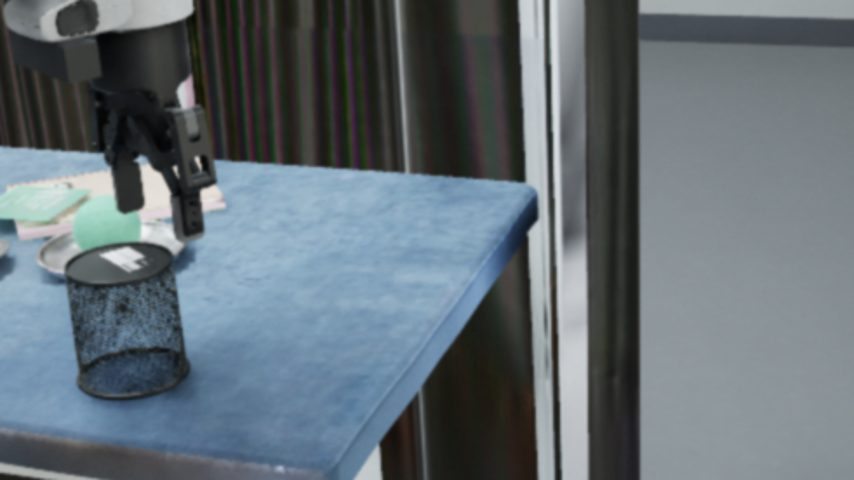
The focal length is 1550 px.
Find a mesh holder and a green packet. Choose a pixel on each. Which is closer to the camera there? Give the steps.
Mesh holder: pixel (91, 268), depth ≈ 116.8 cm
Green packet: pixel (28, 197), depth ≈ 155.5 cm
Comparison: 116.8 < 155.5
Closer: mesh holder
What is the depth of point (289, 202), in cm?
156.1
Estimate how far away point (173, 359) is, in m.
1.234
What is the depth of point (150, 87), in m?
1.111
